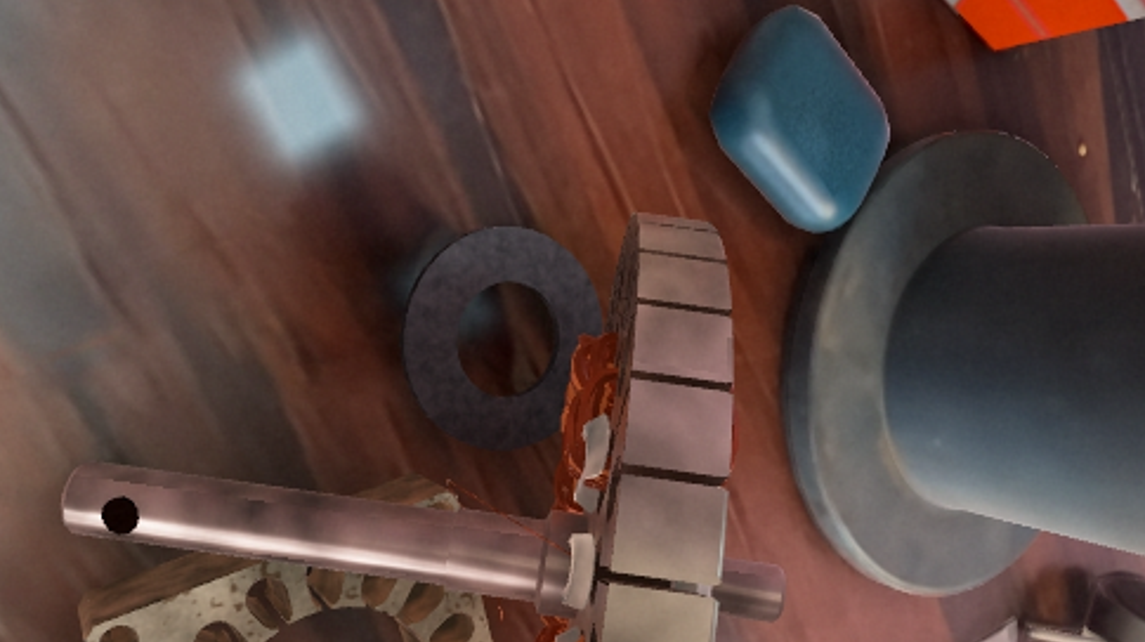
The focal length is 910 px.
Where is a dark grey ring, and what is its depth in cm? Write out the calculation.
Position in the image: (447, 407)
Opposite edges: (451, 436), (540, 233)
Size in the image = sqrt((540 - 451)**2 + (436 - 233)**2) = 222 px
Physical size ~ 5.1 cm
Distance = focal length * physical size / size in the image = 910 * 5.1 / 222 = 20.9 cm
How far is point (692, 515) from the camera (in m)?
0.10
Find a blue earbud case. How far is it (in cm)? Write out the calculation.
Position in the image: (810, 112)
Opposite edges: (737, 47), (866, 191)
Size in the image = sqrt((866 - 737)**2 + (191 - 47)**2) = 193 px
Physical size ~ 5.0 cm
Distance = focal length * physical size / size in the image = 910 * 5.0 / 193 = 23.6 cm
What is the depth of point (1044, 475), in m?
0.23
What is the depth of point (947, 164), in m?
0.27
